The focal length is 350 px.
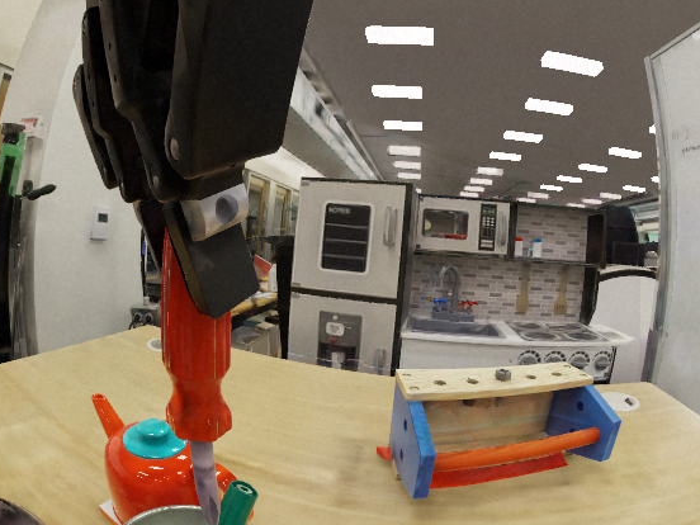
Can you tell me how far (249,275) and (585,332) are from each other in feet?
3.372

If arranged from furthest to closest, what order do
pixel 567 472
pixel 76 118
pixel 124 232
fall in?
pixel 124 232 → pixel 76 118 → pixel 567 472

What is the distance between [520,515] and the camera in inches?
10.79

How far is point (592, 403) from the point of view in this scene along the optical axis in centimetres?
33.4

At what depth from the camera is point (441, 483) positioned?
1.127 ft

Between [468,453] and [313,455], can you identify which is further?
[313,455]

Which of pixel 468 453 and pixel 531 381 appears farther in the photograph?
pixel 531 381

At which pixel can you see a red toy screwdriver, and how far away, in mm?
(207, 358), 105 mm

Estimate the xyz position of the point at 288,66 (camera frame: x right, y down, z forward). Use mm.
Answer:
(-14, -43, 68)

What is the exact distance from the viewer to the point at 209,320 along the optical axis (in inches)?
4.13

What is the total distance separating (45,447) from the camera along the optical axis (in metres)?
0.271

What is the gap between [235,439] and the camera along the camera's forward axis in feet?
1.350

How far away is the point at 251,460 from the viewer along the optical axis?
1.217ft

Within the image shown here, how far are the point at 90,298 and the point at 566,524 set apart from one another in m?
1.350

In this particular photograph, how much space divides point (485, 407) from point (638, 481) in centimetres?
24.1

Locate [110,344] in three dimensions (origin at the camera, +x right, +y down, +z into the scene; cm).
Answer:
(-52.0, 18.7, 63.5)

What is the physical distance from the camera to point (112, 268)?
1.093 meters

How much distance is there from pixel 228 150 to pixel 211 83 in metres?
0.017
